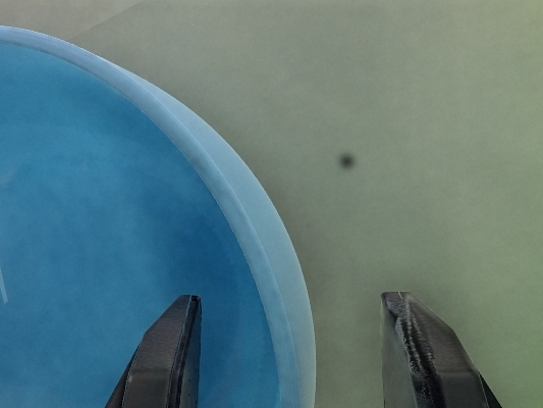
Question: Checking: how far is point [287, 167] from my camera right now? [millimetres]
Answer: ~163 millimetres

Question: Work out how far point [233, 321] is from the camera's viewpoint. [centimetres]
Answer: ~16.8 centimetres

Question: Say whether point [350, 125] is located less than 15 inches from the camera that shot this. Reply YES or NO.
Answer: YES

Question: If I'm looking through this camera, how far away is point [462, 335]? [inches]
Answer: ~6.0 inches

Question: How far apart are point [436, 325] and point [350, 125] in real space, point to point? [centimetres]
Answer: ~5.8 centimetres

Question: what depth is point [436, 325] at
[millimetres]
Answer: ~114 millimetres

